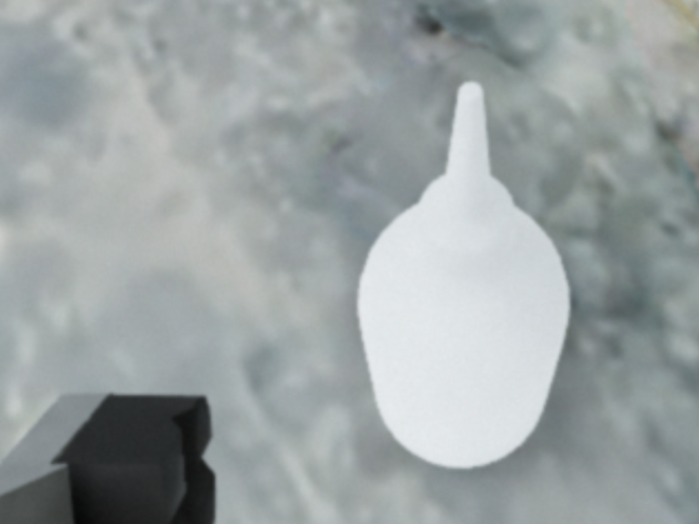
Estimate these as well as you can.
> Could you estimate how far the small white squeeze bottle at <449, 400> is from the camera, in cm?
approximately 13.4 cm
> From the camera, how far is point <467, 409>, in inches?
approximately 5.4 in
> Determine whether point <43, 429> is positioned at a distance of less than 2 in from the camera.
no
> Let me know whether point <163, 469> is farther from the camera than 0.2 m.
no
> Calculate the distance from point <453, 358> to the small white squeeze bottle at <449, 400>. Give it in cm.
approximately 0.9 cm
